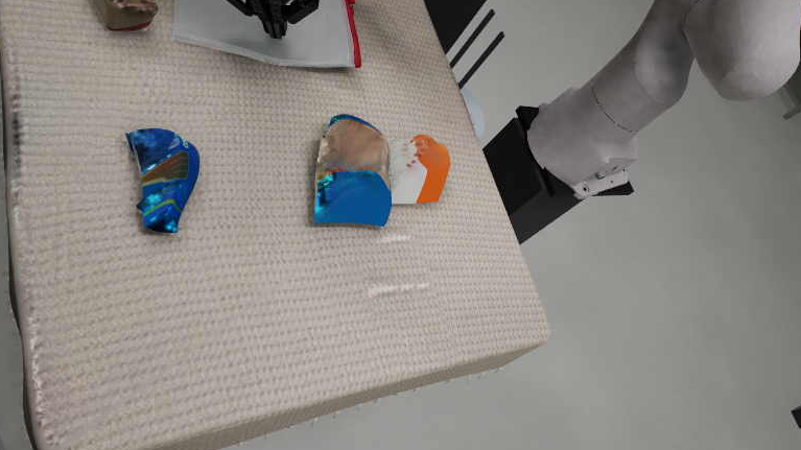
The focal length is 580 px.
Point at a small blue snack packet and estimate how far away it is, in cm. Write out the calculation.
Location: (173, 185)
Edges: (160, 128), (175, 232)
Apparent size = sqrt((175 - 160)**2 + (232 - 128)**2) = 105 px
Real size ~ 11.3 cm
Depth = focal length * real size / apparent size = 580 * 11.3 / 105 = 62.4 cm
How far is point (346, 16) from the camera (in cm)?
82.9
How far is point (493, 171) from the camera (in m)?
1.028
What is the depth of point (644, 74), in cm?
79.1
